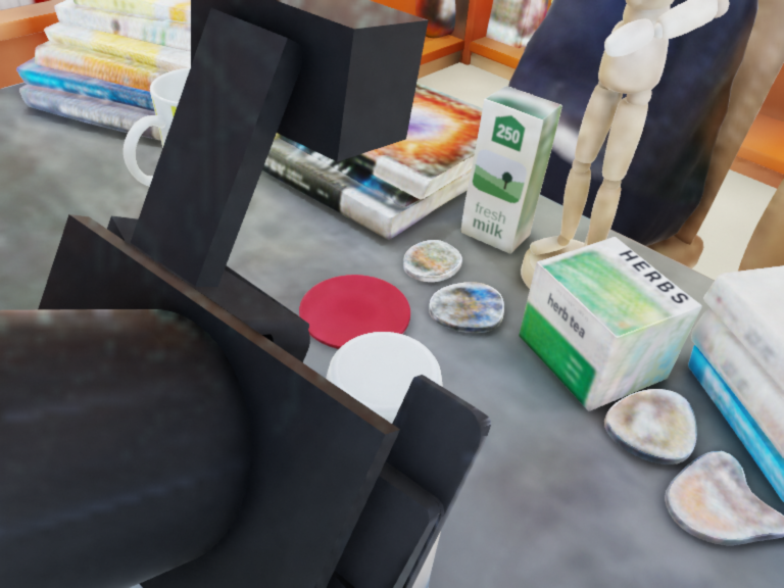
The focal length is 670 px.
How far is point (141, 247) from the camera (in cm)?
13.4
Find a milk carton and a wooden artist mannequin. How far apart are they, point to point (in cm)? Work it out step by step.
Milk carton: pixel (517, 172), depth: about 55.7 cm
Wooden artist mannequin: pixel (634, 68), depth: about 44.4 cm
Difference across the image: about 7.4 cm
Depth difference = 55.7 - 44.4 = 11.3 cm
Total distance = sqrt(difference across the image^2 + depth difference^2) = sqrt(7.4^2 + 11.3^2) = 13.5 cm
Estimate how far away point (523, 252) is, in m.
0.607
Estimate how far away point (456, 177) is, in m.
0.633
